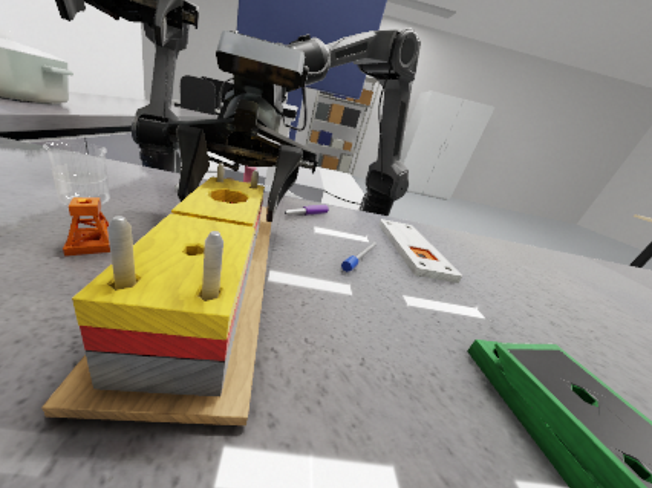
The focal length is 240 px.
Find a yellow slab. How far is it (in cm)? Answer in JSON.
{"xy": [172, 296], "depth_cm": 9.5}
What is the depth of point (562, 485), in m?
0.12
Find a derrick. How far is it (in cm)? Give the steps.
Location: (91, 245)
Opposite edges: (83, 197), (86, 253)
Apparent size = √((86 − 83)² + (253 − 197)²) = 56 px
True size ≈ 4.6 cm
Distance = focal length × true size ÷ apparent size = 240 × 4.6 ÷ 56 = 19.7 cm
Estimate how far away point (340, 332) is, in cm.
17.6
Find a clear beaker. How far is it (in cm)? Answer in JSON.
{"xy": [74, 159], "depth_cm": 23.2}
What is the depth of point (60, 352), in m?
0.12
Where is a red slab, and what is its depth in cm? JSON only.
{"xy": [104, 334], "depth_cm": 9.3}
